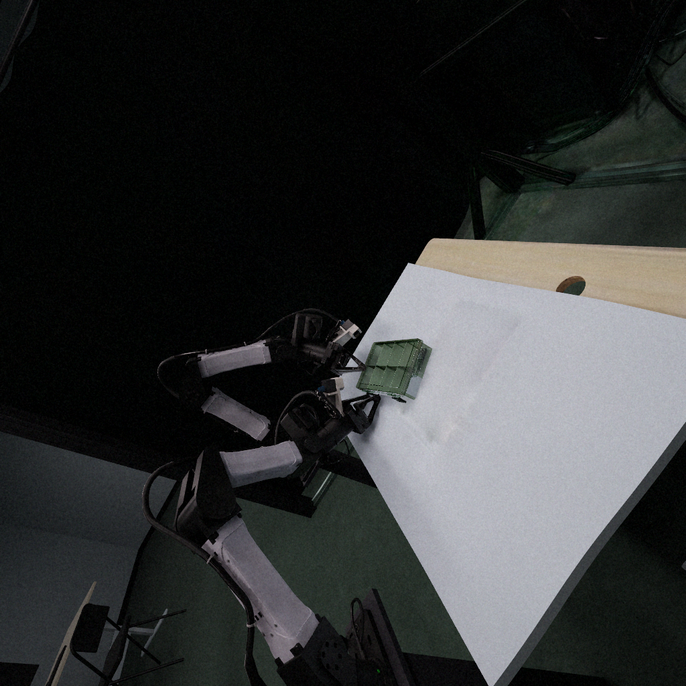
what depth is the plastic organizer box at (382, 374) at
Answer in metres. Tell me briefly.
Depth: 0.86 meters.

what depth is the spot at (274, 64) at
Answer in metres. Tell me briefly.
Depth: 1.57 meters.

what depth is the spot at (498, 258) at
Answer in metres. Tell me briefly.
Depth: 0.80 meters.

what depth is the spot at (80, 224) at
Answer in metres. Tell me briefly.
Depth: 1.50 meters.

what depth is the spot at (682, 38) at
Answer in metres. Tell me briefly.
Depth: 1.41 meters.

